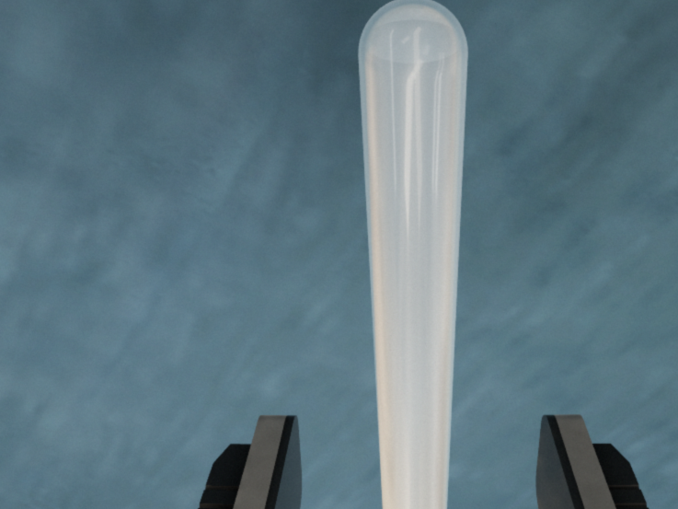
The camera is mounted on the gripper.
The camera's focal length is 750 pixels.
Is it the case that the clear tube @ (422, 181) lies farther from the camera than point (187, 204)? no
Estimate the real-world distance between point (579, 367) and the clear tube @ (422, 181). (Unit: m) They're about 0.098 m apart.
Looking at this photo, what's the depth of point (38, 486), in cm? Roughly 26.9 cm.
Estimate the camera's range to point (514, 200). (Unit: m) Close to 0.176 m.
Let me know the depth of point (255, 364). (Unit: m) 0.221 m or so.
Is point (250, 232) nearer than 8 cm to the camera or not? no
